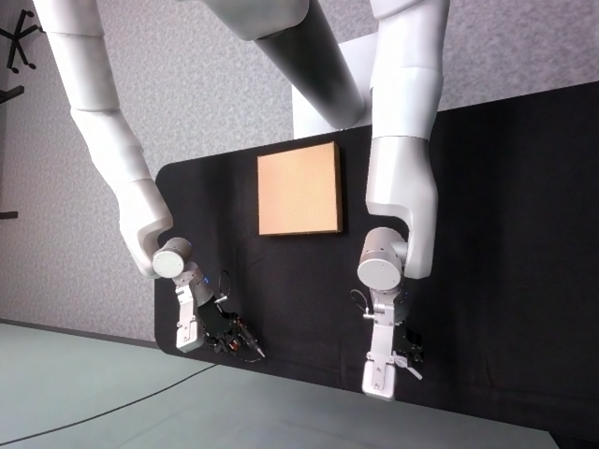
- Okay, the brown cardboard box located at (294,205) versus pixel (306,121): which one's closer to the camera?
= brown cardboard box located at (294,205)
- Pixel (61,50) is how far from the brown cardboard box located at (294,205)? Measure in centimetres. Leave out the unit.
= 50.5
- Give me the range from the camera to pixel (382,60). Measure in centimetres. Leave out the unit.
= 37.2
- Which is more close to camera, pixel (475,347) or pixel (517,50)?
= pixel (475,347)
- Okay, pixel (214,159) versus pixel (532,112): which one's closer to the camera?
= pixel (532,112)
- Distance of pixel (61,50) from camera < 32 centimeters? Yes or no?
= No.
